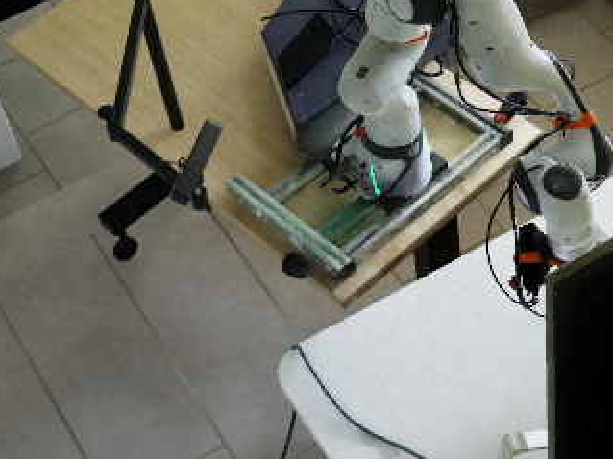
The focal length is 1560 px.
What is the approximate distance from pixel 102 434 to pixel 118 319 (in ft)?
1.161

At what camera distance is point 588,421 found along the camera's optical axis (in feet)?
6.777

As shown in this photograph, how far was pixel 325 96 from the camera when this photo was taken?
3.345 m

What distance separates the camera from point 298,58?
3.395 m

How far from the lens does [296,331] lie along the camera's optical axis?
158.17 inches

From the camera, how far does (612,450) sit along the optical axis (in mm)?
2164

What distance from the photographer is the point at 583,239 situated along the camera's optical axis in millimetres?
2700

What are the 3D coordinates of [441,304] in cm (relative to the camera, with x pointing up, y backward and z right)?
(-14.9, -308.3, 26.7)

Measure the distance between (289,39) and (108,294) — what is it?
1043 millimetres

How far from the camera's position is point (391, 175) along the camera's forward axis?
3.156 metres

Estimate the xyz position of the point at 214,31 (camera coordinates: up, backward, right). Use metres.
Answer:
(0.462, -3.667, -0.215)

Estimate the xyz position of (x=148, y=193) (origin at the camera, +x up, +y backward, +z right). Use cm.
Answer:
(9.5, -411.4, -41.2)

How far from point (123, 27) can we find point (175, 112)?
38.9cm

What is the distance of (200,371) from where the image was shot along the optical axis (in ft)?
13.044

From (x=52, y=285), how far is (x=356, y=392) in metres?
1.474

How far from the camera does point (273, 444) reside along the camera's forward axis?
3.809 metres
